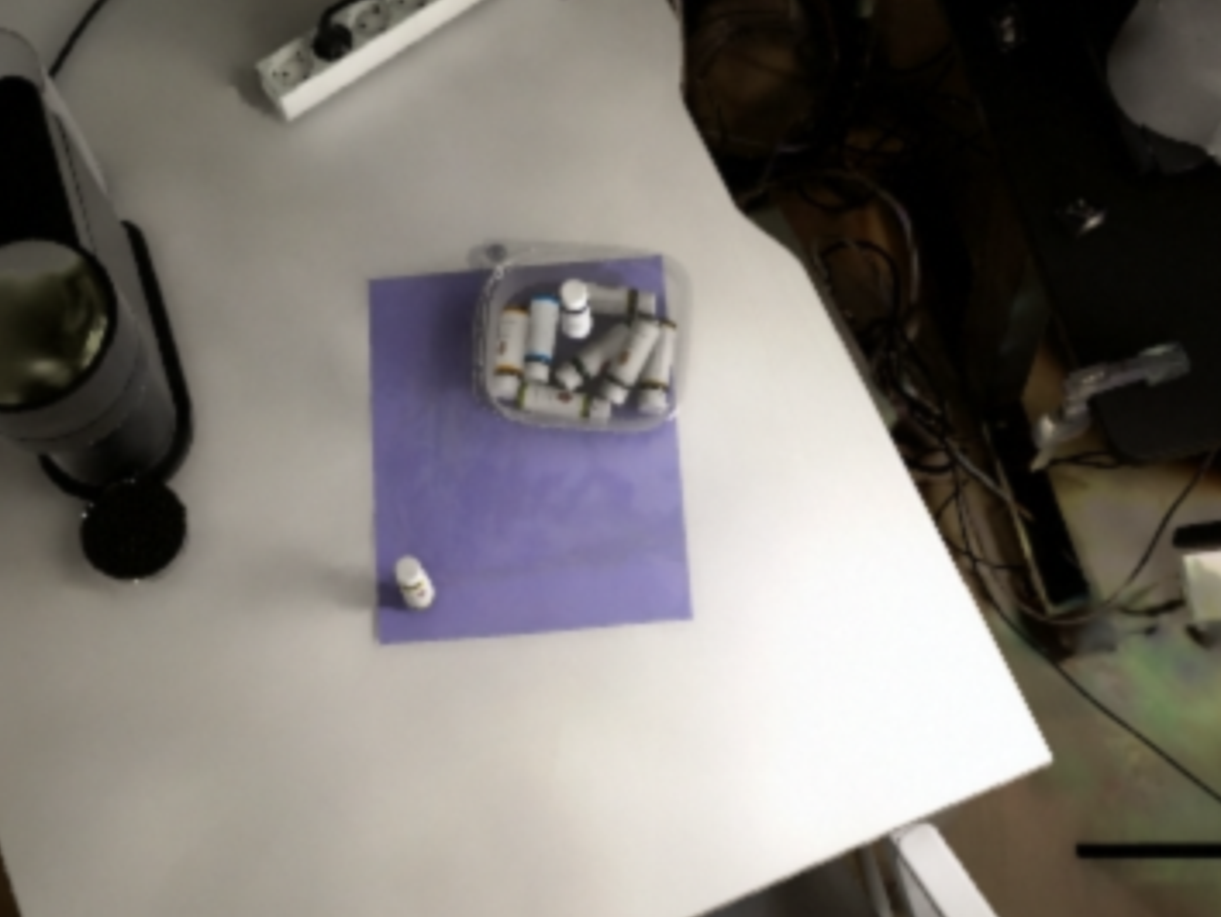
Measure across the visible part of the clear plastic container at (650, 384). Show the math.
Physical span ≈ 18.6 cm
Edge pixels: (466, 330), (689, 341)
Span in the image = sqrt((689 - 466)^2 + (341 - 330)^2) = 223 px
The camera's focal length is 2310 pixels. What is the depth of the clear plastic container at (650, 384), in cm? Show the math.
Distance from the camera = focal length * physical span / span in the image = 2310 * 18.6 / 223 = 192.7 cm
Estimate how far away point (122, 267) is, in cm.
192.3
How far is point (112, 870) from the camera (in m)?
1.841
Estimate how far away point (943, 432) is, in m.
2.613
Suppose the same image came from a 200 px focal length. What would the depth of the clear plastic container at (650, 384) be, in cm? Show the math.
Distance from the camera = focal length * physical span / span in the image = 200 * 18.6 / 223 = 16.7 cm
